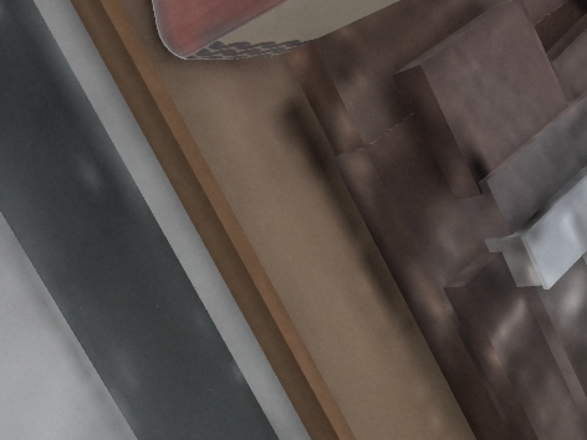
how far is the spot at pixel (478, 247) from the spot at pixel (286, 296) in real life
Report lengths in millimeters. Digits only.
85

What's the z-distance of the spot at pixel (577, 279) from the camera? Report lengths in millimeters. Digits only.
356

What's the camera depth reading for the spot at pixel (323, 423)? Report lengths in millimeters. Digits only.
304

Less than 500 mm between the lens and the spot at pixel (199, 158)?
yes

